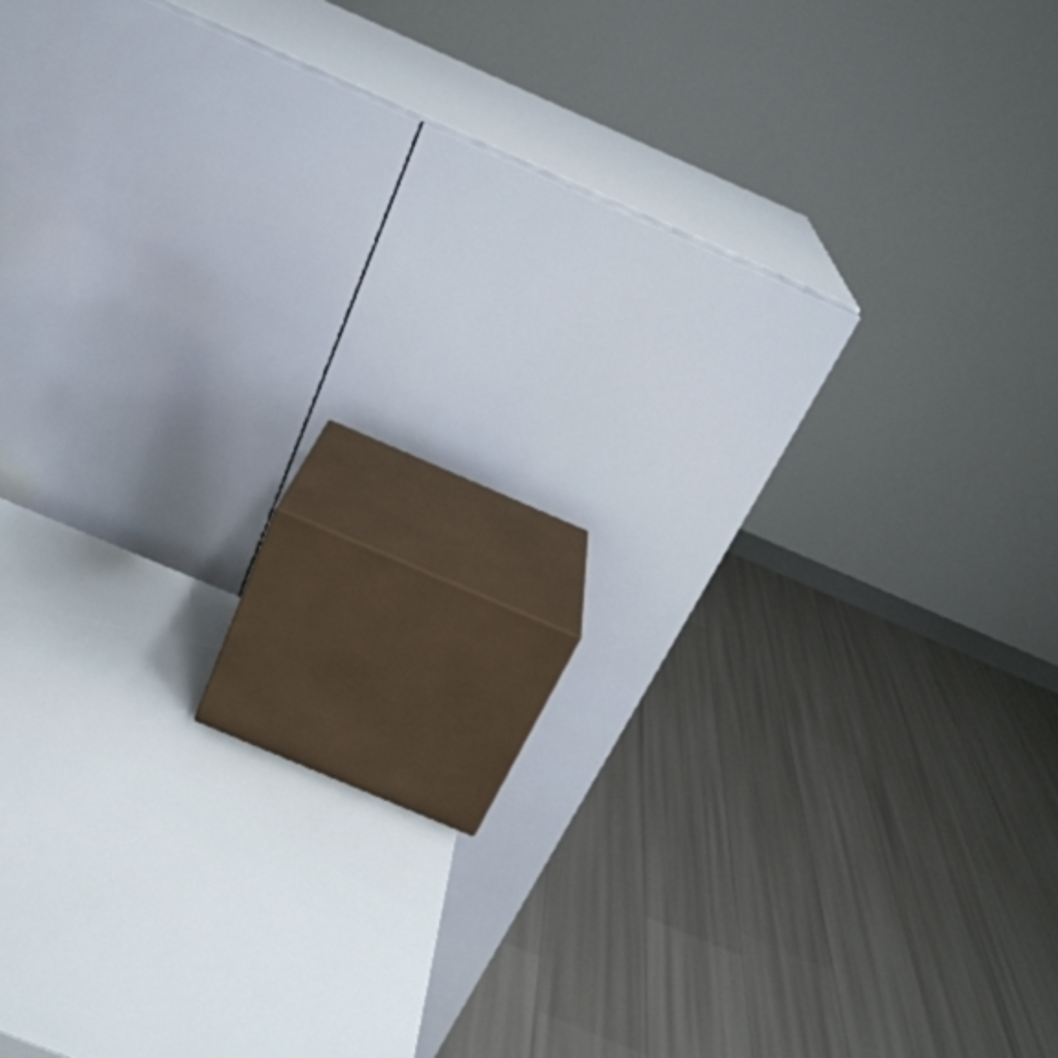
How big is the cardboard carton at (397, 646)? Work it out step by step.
Real span ≈ 28.9 cm
Opposite edges: (341, 782), (467, 479)
Span in pixels = √((467 − 341)² + (782 − 479)²) = 328 px
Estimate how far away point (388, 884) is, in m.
1.040
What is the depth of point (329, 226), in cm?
120.1
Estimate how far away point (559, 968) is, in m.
2.146
